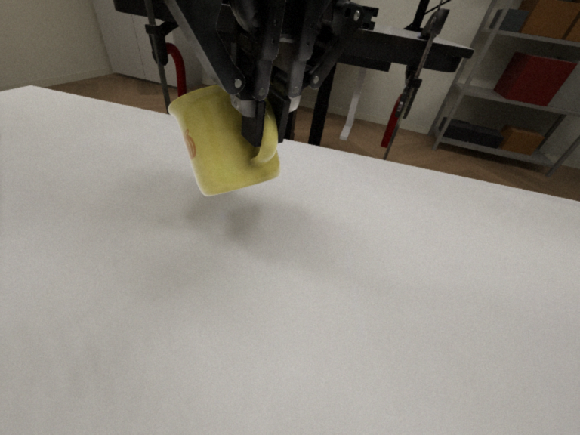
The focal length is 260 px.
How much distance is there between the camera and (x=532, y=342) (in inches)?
8.65

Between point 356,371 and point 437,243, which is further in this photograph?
point 437,243

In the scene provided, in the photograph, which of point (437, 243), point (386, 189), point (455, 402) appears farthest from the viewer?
point (386, 189)

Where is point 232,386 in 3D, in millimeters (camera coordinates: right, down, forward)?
(-38, 111, 168)

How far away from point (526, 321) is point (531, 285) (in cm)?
5.7

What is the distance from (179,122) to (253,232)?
0.424 feet

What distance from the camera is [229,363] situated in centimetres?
17.8

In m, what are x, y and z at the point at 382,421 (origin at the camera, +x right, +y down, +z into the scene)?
(0.059, 0.130, 0.164)

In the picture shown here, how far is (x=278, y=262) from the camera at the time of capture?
253 mm

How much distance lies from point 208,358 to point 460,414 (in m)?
0.175

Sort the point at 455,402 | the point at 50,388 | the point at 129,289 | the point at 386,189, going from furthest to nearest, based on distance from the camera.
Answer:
the point at 386,189 → the point at 129,289 → the point at 455,402 → the point at 50,388

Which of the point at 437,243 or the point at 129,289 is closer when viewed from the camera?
the point at 129,289

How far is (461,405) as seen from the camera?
17.6cm

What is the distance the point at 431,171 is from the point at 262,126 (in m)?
0.379

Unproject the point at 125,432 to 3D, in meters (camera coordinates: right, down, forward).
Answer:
(-0.093, 0.122, 0.145)

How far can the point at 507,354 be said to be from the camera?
209 mm

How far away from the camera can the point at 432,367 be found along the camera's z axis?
0.193 metres

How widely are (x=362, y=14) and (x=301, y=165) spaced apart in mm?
243

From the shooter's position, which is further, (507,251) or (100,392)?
(507,251)

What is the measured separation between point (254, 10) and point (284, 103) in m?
0.060

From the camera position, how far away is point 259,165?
22.7 cm

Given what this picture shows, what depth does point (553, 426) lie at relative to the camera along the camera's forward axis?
17.3 cm

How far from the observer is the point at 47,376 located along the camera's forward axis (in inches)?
6.29
